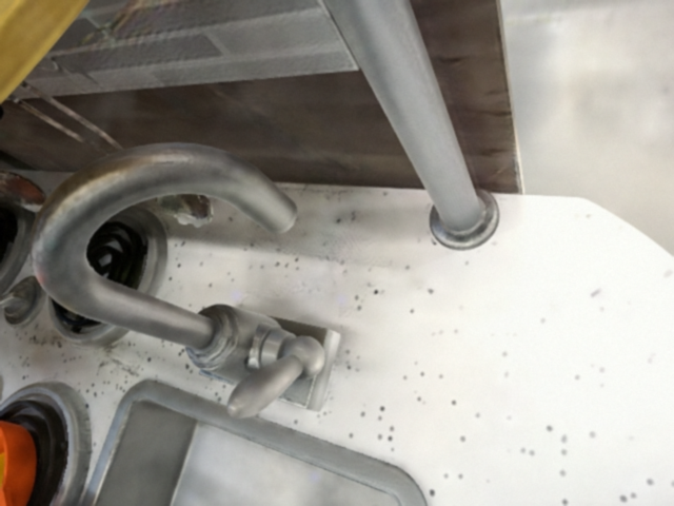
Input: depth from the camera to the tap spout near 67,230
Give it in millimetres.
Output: 154 mm
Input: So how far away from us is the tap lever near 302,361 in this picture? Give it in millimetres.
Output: 254 mm
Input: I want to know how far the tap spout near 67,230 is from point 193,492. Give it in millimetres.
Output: 312 mm
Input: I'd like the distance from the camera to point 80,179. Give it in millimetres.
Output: 150 mm
